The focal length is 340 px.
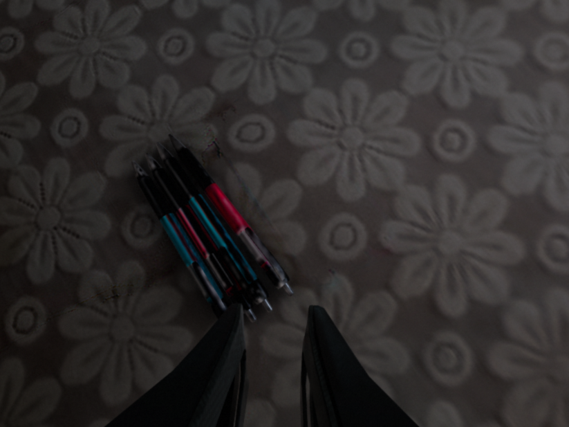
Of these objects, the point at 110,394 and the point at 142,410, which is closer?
the point at 142,410

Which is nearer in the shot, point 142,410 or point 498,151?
point 142,410

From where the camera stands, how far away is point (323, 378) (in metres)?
0.063

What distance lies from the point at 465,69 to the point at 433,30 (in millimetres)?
39

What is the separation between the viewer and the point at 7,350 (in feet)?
0.771

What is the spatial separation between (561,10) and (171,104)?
0.298m

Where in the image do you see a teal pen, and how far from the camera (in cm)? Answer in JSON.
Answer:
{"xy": [194, 262], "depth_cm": 22.3}

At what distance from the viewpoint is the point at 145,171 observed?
0.814 ft

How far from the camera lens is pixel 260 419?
217mm

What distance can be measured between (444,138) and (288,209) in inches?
4.75

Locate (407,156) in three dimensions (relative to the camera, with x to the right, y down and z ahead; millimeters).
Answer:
(86, -40, 236)

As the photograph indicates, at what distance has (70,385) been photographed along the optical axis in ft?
0.750

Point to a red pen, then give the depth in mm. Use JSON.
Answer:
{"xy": [221, 266], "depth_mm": 224}

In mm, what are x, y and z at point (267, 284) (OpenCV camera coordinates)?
(-11, 47, 229)

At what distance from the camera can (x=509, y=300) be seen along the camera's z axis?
217 millimetres

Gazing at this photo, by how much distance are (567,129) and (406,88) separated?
113 mm

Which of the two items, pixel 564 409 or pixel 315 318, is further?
pixel 564 409

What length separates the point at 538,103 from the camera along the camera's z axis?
235 mm

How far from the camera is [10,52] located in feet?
0.892
